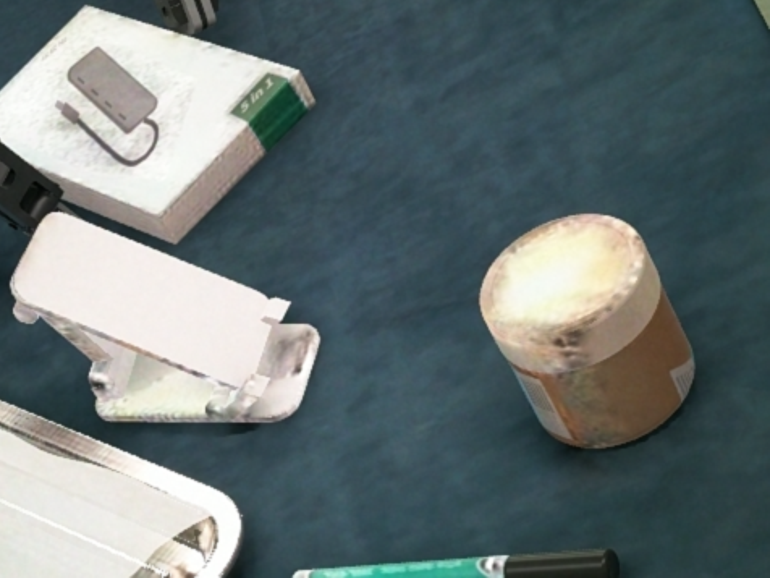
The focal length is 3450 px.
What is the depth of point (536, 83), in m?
1.66
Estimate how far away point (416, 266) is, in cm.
160.1
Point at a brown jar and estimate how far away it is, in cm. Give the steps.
Location: (613, 412)
Endpoints: (537, 416), (687, 341)
Apparent span = √((687 − 537)² + (416 − 341)²) = 168 px
Physical span ≈ 7.1 cm
Depth = focal length × physical span ÷ apparent span = 3450 × 7.1 ÷ 168 = 145.8 cm
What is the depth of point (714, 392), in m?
1.46
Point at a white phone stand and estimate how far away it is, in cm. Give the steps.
Location: (154, 345)
Endpoints: (11, 287), (300, 401)
Apparent span = √((300 − 11)² + (401 − 287)²) = 311 px
Physical span ≈ 14.3 cm
Depth = focal length × physical span ÷ apparent span = 3450 × 14.3 ÷ 311 = 158.6 cm
